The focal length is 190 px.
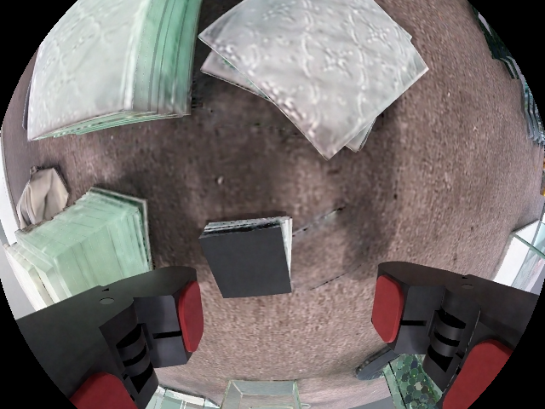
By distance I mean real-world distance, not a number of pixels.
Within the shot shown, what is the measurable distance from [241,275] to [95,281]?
0.272 ft

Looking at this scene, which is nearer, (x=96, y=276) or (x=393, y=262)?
(x=96, y=276)

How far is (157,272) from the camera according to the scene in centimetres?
9.0

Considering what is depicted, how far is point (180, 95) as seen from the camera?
8.2cm

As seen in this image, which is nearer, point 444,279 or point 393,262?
point 444,279

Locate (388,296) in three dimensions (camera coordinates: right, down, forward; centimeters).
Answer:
(5.8, 4.6, 7.7)

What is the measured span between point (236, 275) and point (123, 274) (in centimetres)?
7.1

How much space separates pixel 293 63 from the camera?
72mm

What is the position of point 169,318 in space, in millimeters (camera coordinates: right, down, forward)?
(-42, 46, 62)

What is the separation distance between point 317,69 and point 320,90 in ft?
0.04

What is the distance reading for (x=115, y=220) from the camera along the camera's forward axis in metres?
0.08

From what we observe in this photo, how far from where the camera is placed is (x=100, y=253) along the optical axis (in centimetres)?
6.7

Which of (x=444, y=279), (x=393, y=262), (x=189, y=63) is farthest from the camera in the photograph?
(x=393, y=262)

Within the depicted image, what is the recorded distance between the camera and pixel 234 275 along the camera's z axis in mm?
110

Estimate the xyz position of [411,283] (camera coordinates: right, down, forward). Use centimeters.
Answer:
(6.2, 3.5, 6.6)

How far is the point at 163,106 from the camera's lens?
0.07m

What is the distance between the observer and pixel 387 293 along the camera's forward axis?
79 mm

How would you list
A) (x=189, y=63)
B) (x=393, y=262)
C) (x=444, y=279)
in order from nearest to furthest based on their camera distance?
(x=444, y=279), (x=189, y=63), (x=393, y=262)

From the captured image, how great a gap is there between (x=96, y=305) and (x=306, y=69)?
4.88 inches

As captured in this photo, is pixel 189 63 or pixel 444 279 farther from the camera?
pixel 189 63

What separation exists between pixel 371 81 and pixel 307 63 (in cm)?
3.3

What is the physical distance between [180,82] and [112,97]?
0.04 metres

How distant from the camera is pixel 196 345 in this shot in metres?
0.07
